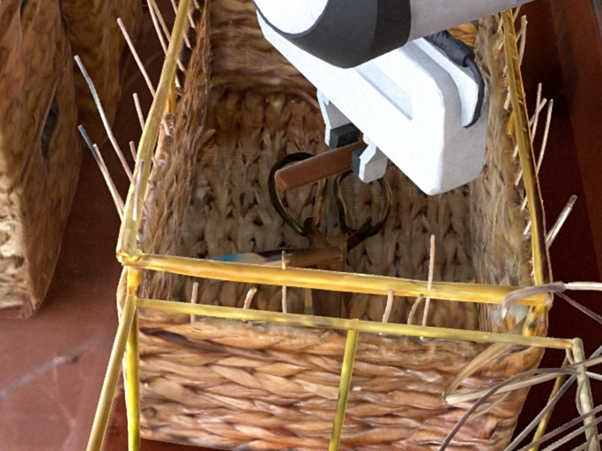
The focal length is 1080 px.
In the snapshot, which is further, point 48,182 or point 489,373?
point 48,182

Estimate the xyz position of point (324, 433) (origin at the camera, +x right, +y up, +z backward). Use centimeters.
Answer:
(1.5, -13.5, -69.9)

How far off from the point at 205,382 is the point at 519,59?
1.070 ft

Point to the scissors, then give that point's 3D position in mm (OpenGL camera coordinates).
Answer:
(345, 238), at (35, -10, -843)

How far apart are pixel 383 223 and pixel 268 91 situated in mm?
209

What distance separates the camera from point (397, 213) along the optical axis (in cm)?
90.2

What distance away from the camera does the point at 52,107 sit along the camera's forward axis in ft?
3.338

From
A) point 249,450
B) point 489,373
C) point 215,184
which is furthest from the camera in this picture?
point 215,184

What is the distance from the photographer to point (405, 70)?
1.947 ft

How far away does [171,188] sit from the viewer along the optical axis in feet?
2.462

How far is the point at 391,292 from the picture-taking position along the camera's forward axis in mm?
610

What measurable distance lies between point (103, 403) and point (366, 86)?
23.9cm

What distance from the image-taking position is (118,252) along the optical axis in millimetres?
610

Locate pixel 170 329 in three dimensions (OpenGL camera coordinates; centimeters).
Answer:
(-7.8, -6.2, -64.4)

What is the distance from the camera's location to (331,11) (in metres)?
0.444

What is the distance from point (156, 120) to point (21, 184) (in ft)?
0.811

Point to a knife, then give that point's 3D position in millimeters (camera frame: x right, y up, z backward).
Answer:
(303, 171), at (2, 34, -689)

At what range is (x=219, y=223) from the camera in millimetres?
879

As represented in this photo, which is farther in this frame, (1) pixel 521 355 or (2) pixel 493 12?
(1) pixel 521 355
